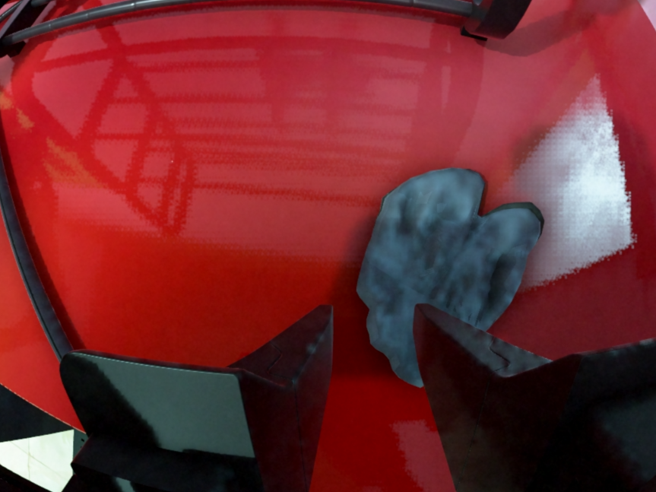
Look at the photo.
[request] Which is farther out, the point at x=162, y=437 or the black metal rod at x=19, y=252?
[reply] The black metal rod at x=19, y=252, by depth.
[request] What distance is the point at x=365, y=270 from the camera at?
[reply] About 15.3 centimetres.
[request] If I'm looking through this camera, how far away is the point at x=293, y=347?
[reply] 7.3 centimetres.
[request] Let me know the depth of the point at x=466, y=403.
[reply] The depth is 6.6 centimetres.
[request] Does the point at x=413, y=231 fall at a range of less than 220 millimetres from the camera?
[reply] Yes
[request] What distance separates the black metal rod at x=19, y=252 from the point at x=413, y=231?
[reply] Around 22.7 centimetres, point to point.
